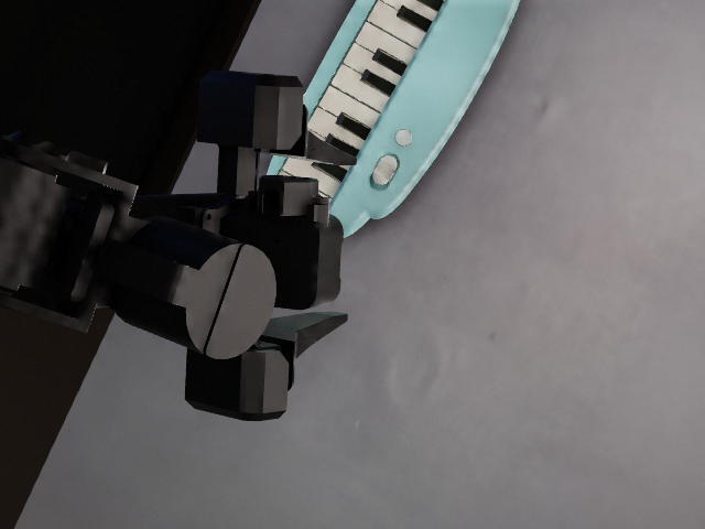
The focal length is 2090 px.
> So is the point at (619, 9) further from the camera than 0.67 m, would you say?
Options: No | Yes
Yes
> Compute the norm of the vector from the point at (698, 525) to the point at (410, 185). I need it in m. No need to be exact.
0.3 m
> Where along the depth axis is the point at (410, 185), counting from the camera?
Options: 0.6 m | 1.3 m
1.3 m
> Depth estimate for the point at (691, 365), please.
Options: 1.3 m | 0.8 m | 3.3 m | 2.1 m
1.3 m
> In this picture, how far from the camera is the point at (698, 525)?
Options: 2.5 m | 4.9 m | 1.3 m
1.3 m
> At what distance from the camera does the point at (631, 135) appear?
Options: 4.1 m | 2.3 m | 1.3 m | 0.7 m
1.3 m
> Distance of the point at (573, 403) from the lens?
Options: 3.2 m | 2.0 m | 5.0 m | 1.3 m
1.3 m
